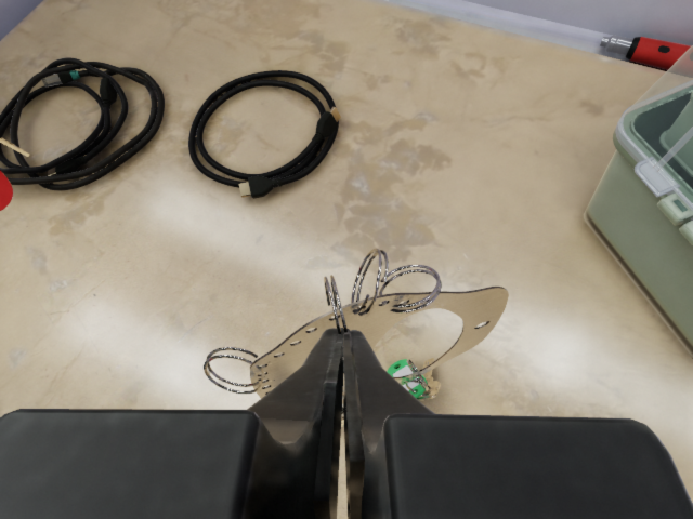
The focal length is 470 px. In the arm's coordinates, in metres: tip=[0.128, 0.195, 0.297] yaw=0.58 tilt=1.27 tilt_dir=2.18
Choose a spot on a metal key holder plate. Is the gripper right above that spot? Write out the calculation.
Metal key holder plate: pixel (374, 311)
Where the gripper would land: (380, 413)
Offset right in the picture ≈ 0.009 m
Offset up in the picture ≈ 0.008 m
Picture right, in the arm's axes = (cos(yaw), sin(yaw)) = (cos(0.58), sin(0.58)) = (0.836, 0.548)
Picture up, in the arm's axes = (-sin(yaw), cos(yaw)) = (-0.548, 0.836)
Move = offset right * picture right + offset up * picture up = 0.009 * (0.836, 0.548) + 0.008 * (-0.548, 0.836) = (0.003, 0.012) m
Target = tip + move = (0.128, 0.195) + (0.003, 0.012) = (0.131, 0.207) m
Length of the move = sqrt(0.003^2 + 0.012^2) = 0.012 m
Lined up (within 0.02 m)? 0.012 < 0.02, so yes
